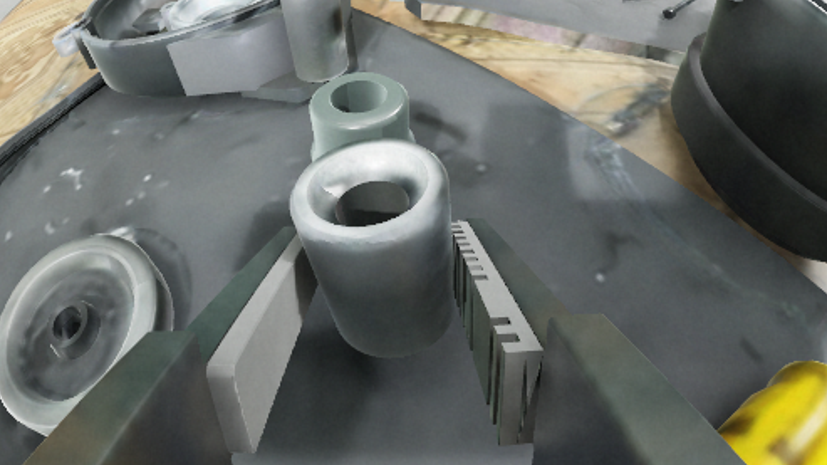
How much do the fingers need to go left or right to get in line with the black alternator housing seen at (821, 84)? 12.5cm to the right
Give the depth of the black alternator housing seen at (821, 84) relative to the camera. 9.9cm
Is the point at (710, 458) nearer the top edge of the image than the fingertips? no
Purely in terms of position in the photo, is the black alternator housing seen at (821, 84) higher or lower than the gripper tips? higher
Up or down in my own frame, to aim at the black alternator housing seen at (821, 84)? up
